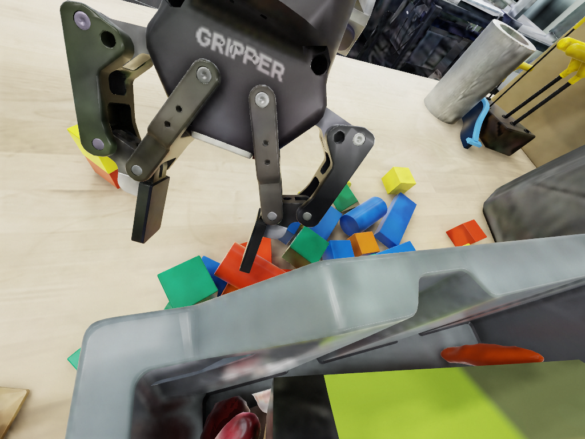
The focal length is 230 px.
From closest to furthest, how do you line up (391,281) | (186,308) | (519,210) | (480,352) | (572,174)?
(391,281) → (186,308) → (480,352) → (572,174) → (519,210)

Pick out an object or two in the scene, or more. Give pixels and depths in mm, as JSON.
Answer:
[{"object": "gray cylinder", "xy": [472, 75], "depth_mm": 443}, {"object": "blue block", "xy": [399, 207], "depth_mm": 322}, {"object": "red block", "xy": [470, 236], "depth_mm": 321}, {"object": "yellow block", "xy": [403, 178], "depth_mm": 332}]

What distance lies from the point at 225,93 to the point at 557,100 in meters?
0.776

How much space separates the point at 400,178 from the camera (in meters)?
0.329

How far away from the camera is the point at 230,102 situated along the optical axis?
4.22 inches

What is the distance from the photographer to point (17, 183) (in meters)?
0.206

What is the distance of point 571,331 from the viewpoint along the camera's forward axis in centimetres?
19.9

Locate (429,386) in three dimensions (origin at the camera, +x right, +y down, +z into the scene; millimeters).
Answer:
(68, 82, 115)

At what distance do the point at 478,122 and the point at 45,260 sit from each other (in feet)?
2.265

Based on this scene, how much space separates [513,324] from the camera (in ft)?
0.769

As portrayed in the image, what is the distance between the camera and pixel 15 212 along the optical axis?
19.6 cm

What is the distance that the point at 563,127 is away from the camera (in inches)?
20.21

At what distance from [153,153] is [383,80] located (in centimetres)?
56.5

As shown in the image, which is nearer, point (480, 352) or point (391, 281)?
point (391, 281)

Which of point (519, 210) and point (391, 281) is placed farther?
point (519, 210)

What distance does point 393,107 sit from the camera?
1.577 feet

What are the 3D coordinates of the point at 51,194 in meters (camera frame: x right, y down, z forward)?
(-0.218, -0.023, 0.210)

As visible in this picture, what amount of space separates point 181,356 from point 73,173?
0.239 metres
